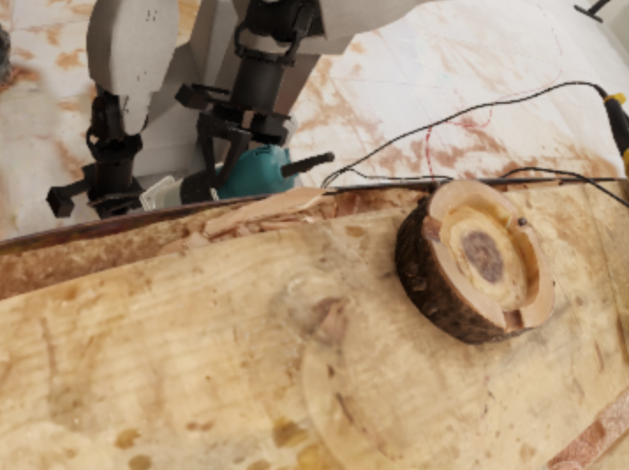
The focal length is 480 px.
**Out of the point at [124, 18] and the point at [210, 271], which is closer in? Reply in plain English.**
The point at [210, 271], I think.

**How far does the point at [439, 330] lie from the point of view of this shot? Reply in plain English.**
0.40 meters.

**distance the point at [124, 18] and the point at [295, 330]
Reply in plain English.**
Somewhere around 0.40 meters.

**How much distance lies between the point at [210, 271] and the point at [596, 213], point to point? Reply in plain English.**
0.55 meters

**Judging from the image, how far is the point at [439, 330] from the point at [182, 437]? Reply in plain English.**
My estimate is 0.23 meters.

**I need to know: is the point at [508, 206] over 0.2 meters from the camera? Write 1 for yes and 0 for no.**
1

